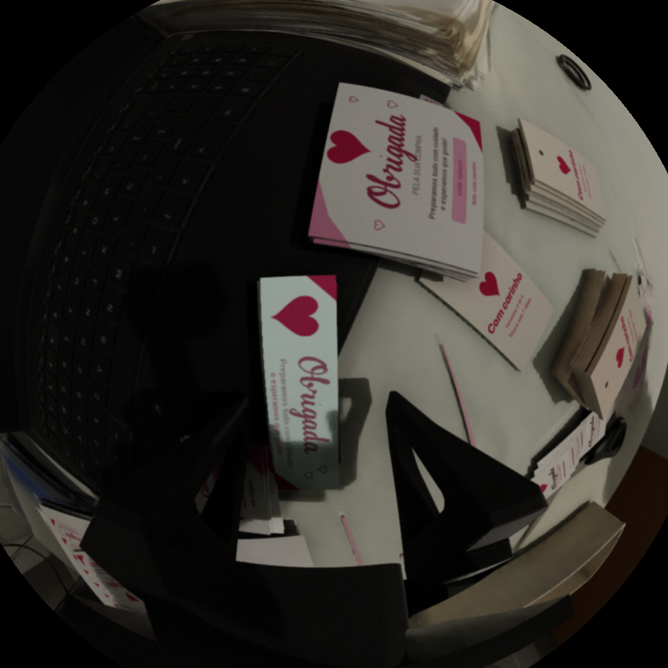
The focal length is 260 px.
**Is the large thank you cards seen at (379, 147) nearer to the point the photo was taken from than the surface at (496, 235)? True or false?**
True.

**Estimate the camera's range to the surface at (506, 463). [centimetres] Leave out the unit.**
14.2

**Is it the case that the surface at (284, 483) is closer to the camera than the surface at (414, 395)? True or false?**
True.

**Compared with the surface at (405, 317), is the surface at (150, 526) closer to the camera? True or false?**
True.

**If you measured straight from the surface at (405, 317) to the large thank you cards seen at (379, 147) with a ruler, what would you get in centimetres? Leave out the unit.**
8.0

